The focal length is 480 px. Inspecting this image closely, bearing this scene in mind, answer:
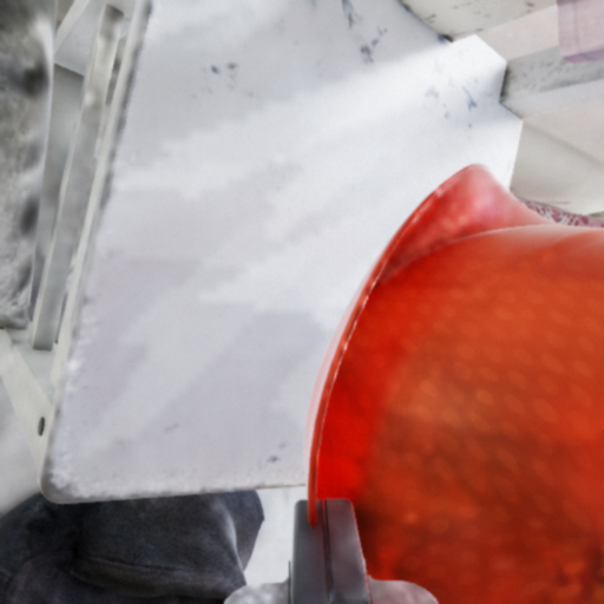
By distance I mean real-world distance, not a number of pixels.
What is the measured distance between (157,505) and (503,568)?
0.36 meters

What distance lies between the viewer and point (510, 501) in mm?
103

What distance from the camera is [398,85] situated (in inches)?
10.69

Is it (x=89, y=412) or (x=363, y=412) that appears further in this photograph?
(x=89, y=412)

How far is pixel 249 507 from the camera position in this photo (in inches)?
19.35

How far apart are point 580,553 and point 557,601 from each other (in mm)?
13

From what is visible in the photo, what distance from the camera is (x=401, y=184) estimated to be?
28.1 cm

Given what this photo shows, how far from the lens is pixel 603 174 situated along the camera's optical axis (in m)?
0.64

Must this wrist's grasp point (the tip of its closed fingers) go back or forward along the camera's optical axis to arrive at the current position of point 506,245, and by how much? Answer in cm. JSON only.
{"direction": "forward", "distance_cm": 2.6}

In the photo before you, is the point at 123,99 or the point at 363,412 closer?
the point at 363,412

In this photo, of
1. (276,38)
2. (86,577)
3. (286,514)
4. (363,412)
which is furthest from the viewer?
(286,514)

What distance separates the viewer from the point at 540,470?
102 millimetres

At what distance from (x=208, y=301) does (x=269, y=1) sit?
0.14 metres

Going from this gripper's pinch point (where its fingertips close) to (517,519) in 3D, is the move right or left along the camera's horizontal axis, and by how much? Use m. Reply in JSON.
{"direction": "right", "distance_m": 0.040}

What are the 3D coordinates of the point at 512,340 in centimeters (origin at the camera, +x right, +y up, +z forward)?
(5.3, -1.0, 12.0)

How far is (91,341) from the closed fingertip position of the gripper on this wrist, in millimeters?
120

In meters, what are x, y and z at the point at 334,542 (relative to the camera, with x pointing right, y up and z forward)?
(0.007, -0.049, 0.099)

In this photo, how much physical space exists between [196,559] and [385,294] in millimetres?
331

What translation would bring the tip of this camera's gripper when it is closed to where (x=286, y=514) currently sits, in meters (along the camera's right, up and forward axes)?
(-0.023, -0.173, 0.401)

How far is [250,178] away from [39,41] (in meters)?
0.23

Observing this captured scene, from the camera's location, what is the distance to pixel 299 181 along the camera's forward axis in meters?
0.24

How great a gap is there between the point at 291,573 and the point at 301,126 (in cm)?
19.9

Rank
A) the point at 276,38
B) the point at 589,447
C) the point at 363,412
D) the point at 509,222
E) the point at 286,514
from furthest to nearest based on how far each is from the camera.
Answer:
the point at 286,514 → the point at 276,38 → the point at 509,222 → the point at 363,412 → the point at 589,447

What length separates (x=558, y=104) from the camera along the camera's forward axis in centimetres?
31.5

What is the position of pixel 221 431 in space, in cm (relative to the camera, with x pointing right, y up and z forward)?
(-3.8, -6.1, 22.8)

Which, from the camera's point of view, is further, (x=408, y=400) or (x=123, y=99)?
(x=123, y=99)

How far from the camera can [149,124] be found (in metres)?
0.19
